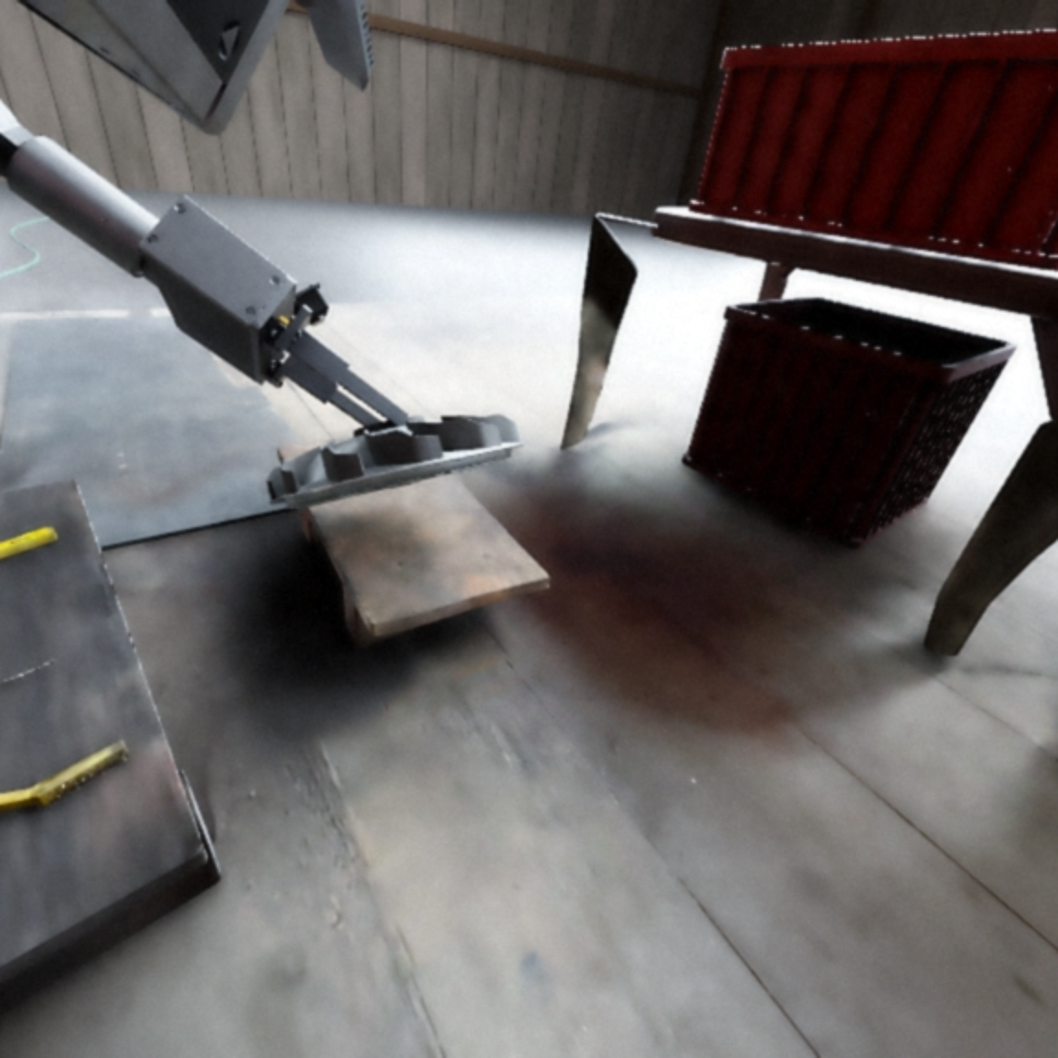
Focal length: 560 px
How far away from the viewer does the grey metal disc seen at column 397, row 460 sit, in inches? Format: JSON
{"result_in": 15.1}
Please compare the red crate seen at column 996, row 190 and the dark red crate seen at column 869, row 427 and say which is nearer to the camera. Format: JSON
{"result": "red crate"}
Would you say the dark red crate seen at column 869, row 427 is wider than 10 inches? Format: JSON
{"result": true}
